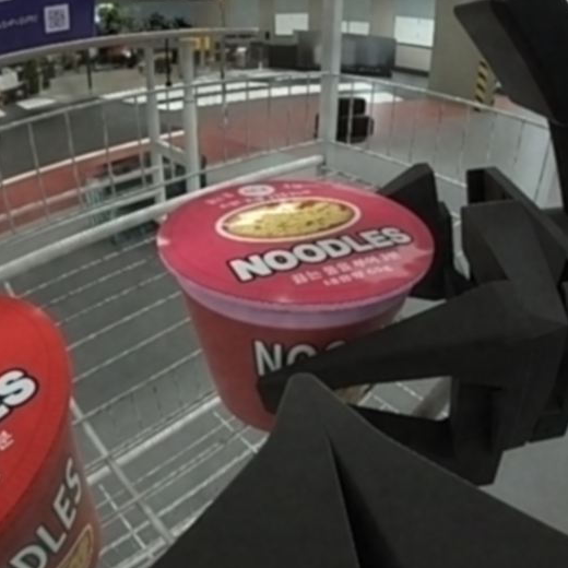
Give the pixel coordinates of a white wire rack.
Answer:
(324, 168)

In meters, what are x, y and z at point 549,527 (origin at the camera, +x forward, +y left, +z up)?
(0.026, -0.023, -0.020)

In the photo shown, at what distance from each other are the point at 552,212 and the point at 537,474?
2.881 ft

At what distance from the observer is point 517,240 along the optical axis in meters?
0.11

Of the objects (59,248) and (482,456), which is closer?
(482,456)

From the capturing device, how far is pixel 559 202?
279 millimetres

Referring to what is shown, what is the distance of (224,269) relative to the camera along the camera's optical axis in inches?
4.48

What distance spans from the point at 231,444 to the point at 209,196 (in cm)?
74.6

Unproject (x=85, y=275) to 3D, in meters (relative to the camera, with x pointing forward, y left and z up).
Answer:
(1.313, 0.679, 0.031)

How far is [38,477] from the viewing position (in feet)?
0.20

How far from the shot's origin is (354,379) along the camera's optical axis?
109mm

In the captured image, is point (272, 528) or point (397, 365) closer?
point (272, 528)

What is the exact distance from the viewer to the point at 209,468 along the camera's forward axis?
2.477 ft

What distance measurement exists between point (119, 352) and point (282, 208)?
3.240ft

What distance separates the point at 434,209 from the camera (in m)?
0.17

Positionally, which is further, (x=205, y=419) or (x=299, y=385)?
(x=205, y=419)

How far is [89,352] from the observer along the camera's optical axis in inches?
39.64

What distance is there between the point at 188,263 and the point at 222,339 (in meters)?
0.03
